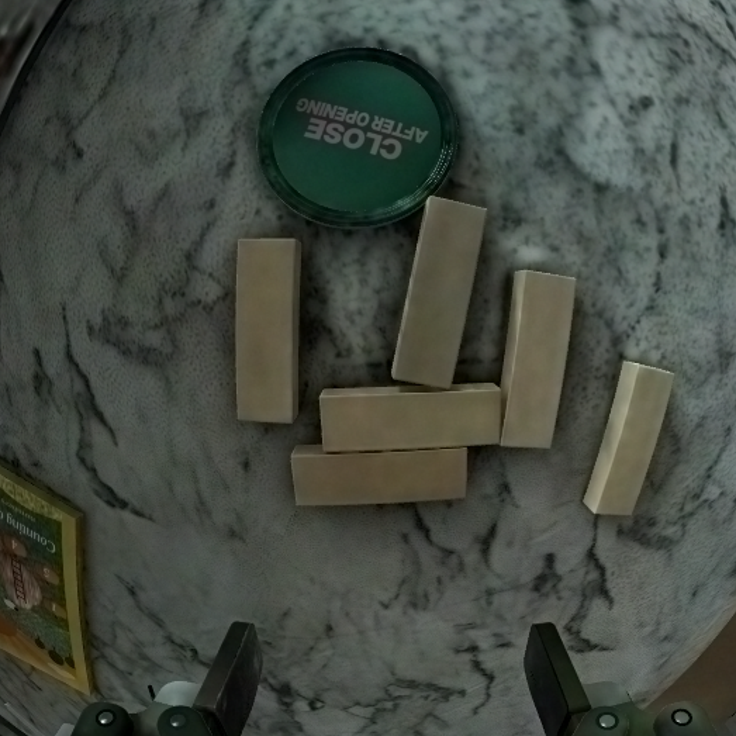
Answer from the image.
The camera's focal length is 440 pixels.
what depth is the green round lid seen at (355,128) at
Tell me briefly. 16.6 centimeters or so.
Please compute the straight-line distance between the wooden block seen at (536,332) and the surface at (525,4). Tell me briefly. Estimated: 17.0 centimeters.
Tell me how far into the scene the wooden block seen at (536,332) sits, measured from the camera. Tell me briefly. It's roughly 16.9 centimeters from the lens.
